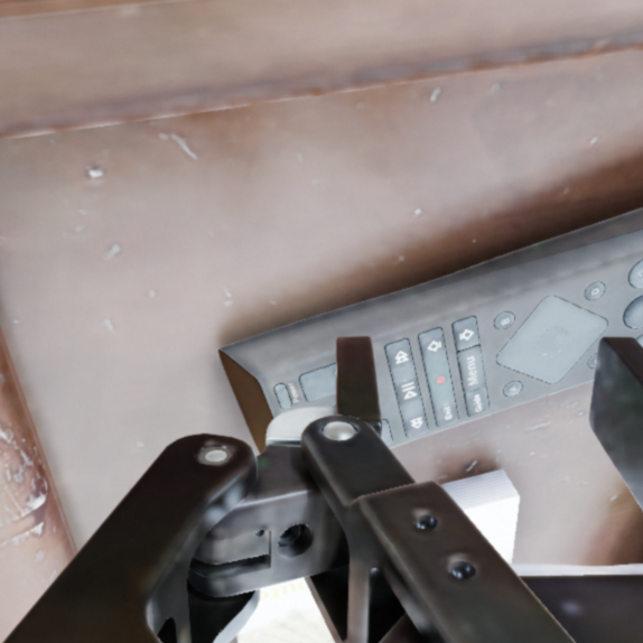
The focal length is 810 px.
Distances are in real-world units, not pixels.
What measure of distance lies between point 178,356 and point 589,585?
0.142 m

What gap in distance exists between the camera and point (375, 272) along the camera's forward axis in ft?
0.720

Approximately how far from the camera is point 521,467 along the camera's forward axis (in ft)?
0.926

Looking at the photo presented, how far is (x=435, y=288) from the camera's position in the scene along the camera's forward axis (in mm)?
212

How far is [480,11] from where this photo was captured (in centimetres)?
15.8

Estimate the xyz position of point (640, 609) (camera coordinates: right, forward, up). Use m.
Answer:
(0.036, 0.092, -0.033)

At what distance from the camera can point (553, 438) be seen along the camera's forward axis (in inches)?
10.95

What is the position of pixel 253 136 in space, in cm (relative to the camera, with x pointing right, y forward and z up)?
(-1.6, 18.8, 4.3)

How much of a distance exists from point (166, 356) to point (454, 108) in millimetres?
99

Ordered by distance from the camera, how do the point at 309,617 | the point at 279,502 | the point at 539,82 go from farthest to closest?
the point at 309,617 > the point at 539,82 > the point at 279,502

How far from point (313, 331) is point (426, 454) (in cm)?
7.6

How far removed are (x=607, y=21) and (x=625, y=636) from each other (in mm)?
132

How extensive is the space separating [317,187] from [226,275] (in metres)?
0.032

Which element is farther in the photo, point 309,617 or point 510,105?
point 309,617

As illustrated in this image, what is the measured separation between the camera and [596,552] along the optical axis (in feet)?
1.065

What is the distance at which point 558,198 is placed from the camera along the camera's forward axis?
0.726 ft

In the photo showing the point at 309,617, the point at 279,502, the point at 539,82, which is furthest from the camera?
the point at 309,617

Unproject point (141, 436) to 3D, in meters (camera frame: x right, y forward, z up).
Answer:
(-0.050, 0.230, -0.032)

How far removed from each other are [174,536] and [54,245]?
0.360 feet

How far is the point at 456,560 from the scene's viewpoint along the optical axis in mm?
90

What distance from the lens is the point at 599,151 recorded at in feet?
0.709
